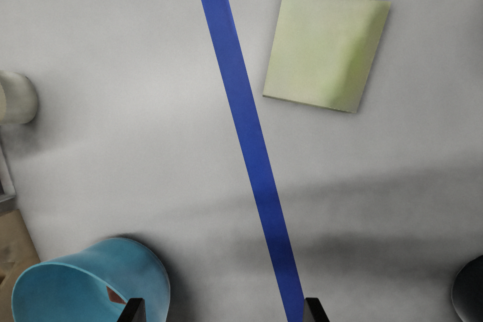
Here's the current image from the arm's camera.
| TCP correction for the spot at 435,320 | 0.196 meters right, 0.086 meters down |
| TCP correction for the spot at 397,99 | 0.138 meters right, 0.117 meters up |
| approach-axis distance from fingertips to the spot at 435,320 | 0.043 meters |
| the spot at 397,99 distance along gripper axis | 0.050 meters |
